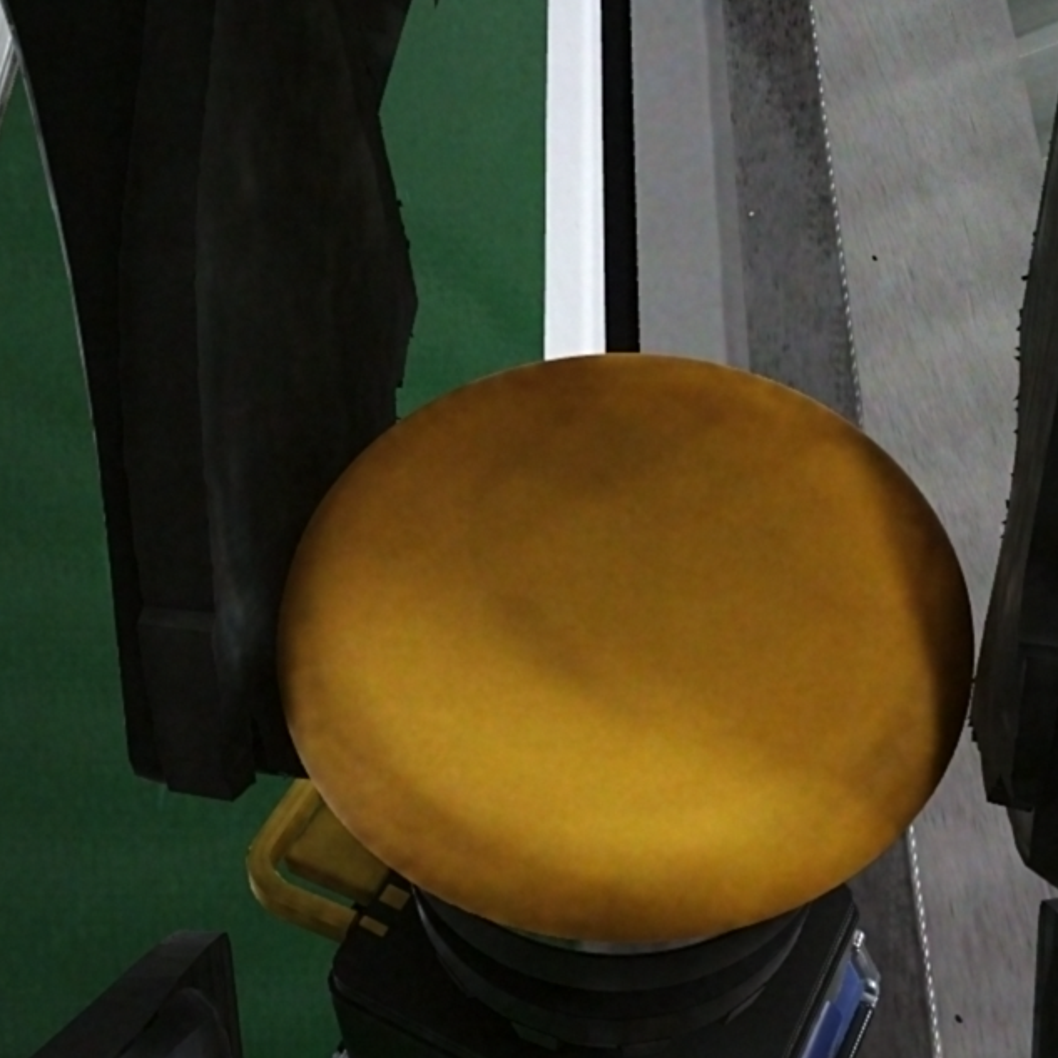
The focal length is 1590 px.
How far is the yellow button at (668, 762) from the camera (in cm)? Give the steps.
Physical span ~ 3.2 cm
Endpoints: (284, 710), (930, 798)
Span in the image = sqrt((930 - 284)**2 + (798 - 710)**2) = 652 px
Distance = focal length * physical span / span in the image = 1590 * 3.2 / 652 = 7.8 cm
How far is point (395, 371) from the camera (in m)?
0.101
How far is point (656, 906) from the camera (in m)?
0.072
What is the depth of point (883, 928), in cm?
41.2
